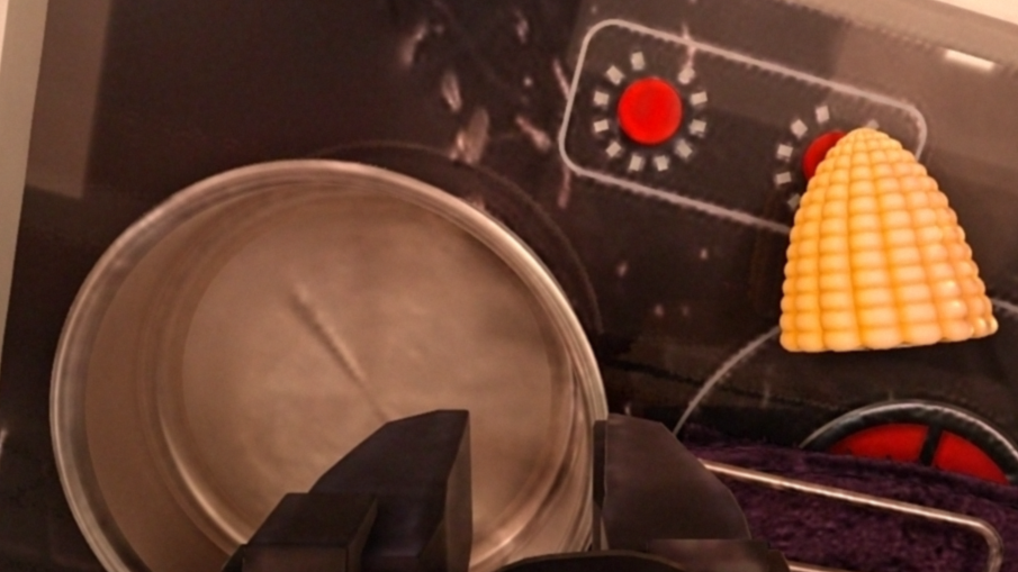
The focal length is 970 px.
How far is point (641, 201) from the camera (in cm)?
19.0
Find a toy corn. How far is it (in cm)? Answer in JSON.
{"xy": [876, 261], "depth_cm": 16.2}
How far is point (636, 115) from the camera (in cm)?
18.3
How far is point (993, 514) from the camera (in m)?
0.18
